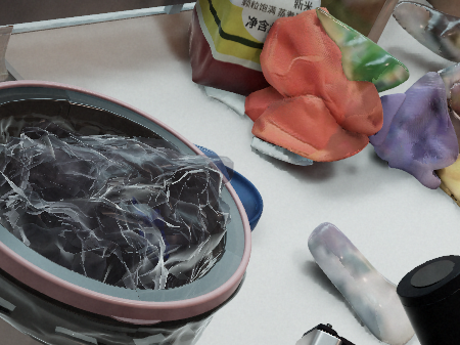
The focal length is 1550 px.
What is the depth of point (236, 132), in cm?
182.1
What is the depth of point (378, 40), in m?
2.176
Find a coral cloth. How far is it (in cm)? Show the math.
Position in the image: (283, 114)
Edge pixels: (263, 45), (350, 156)
Apparent span = √((350 − 263)² + (156 − 45)²) = 141 px
Actual span ≈ 16.7 cm
Distance = focal length × actual span ÷ apparent span = 1550 × 16.7 ÷ 141 = 183.6 cm
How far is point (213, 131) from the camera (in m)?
1.799
